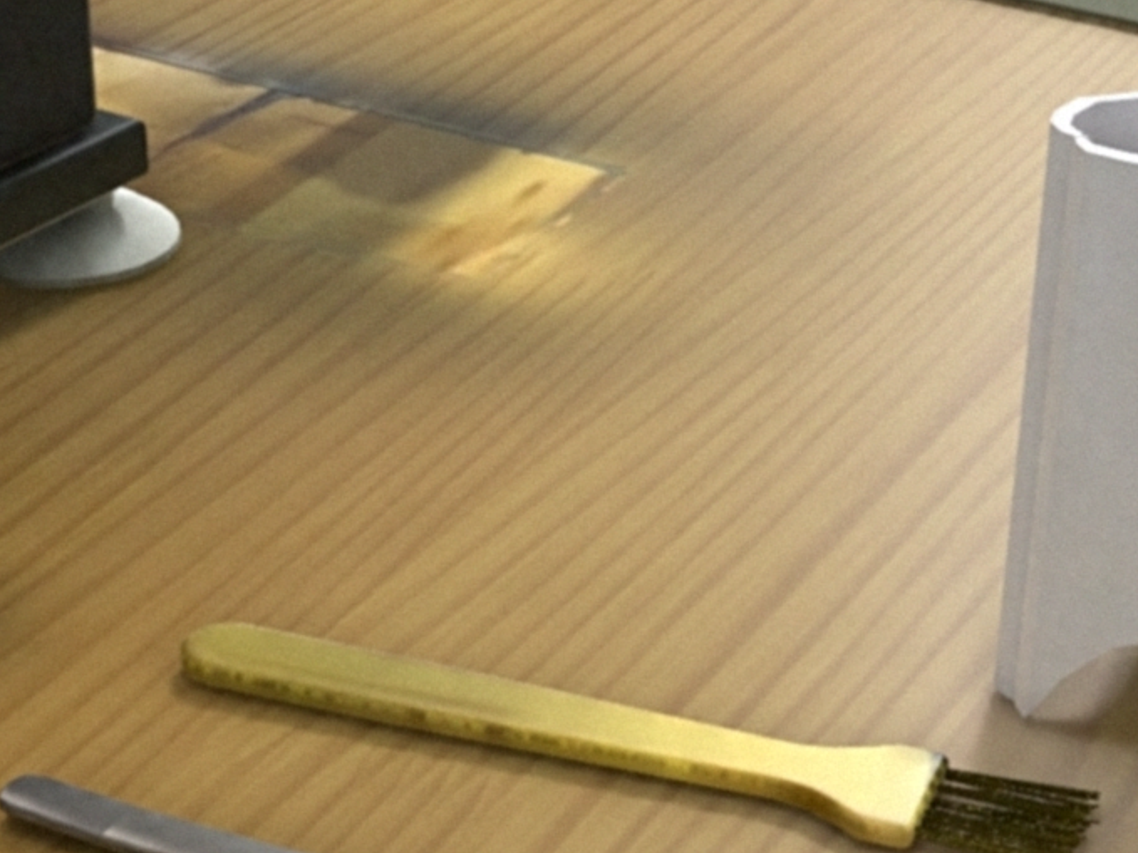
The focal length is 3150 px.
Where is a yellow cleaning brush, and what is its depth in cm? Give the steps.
Position in the image: (476, 709)
Opposite edges: (181, 652), (1082, 832)
Apparent size = sqrt((1082 - 181)**2 + (832 - 652)**2) = 919 px
Physical size ~ 12.1 cm
Depth = focal length * physical size / apparent size = 3150 * 12.1 / 919 = 41.5 cm
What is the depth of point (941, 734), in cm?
41.6
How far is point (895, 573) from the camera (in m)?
0.453
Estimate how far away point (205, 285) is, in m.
0.523
